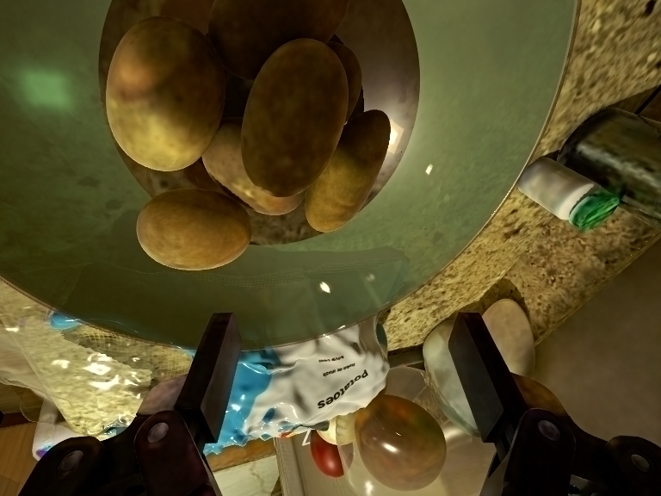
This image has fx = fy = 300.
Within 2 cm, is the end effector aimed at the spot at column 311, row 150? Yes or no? No.
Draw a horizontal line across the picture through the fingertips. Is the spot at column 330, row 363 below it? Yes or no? Yes.
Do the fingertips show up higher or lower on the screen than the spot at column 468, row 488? The fingertips are higher in the picture.
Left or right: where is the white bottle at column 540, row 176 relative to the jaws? Right, that's it.
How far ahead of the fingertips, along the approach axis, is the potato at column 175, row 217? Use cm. About 5.2 cm along the axis.
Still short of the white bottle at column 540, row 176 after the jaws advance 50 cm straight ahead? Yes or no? No.
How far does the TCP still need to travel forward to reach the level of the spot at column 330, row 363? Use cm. 8.7 cm more.
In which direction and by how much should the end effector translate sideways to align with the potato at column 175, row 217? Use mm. It's 92 mm to the left.
